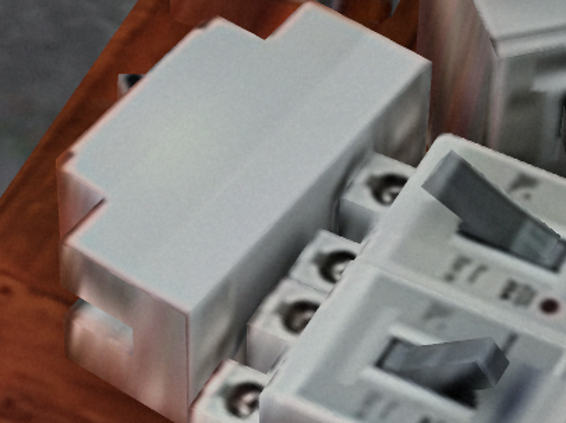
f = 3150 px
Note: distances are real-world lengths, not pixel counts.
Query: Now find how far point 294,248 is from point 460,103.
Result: 4.1 cm.
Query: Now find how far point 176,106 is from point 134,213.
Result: 2.6 cm.
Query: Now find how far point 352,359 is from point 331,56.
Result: 7.6 cm.
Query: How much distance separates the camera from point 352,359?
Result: 50.8 cm.
